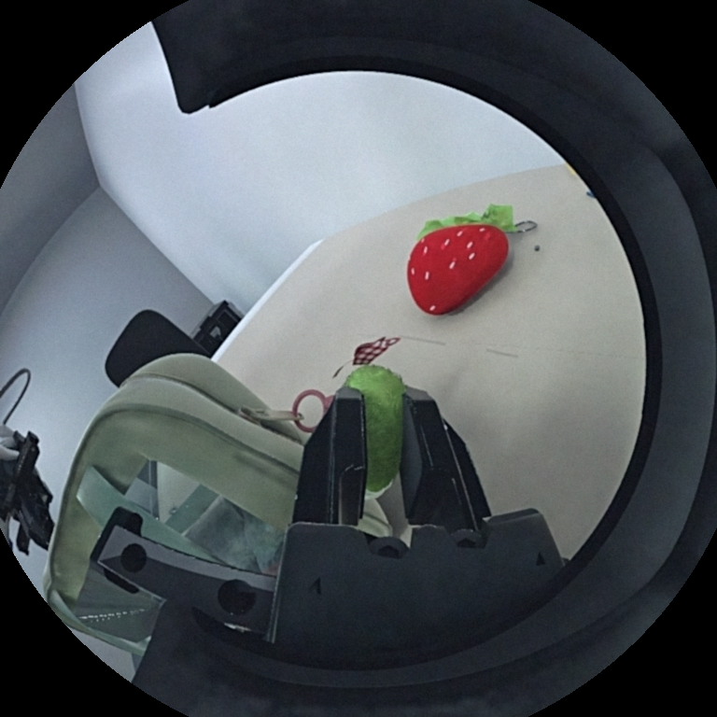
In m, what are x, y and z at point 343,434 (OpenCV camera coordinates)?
(-0.004, 0.018, 0.064)

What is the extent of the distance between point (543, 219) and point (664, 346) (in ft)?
1.042

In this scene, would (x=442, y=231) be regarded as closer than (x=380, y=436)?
No

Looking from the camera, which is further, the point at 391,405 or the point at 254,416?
the point at 254,416

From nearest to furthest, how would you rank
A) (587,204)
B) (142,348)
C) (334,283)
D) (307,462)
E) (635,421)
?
1. (307,462)
2. (635,421)
3. (587,204)
4. (334,283)
5. (142,348)

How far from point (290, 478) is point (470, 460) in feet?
0.192

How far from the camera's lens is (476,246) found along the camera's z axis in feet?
0.617

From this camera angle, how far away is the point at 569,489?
3.59 inches

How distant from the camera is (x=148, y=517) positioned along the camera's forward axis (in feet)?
0.206

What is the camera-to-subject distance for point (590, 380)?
11.4 centimetres

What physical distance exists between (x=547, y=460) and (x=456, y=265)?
153 millimetres

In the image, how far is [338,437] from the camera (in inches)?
2.48

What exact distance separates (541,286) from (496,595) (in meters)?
0.220

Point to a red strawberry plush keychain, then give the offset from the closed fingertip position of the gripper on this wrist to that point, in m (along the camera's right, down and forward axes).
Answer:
[476,245], offset (0.085, -0.100, 0.080)

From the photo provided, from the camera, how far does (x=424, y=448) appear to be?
0.061 meters

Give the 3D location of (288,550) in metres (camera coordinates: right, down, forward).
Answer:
(-0.008, 0.021, 0.024)

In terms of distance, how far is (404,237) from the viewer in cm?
39.9

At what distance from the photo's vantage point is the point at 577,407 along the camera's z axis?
0.367ft
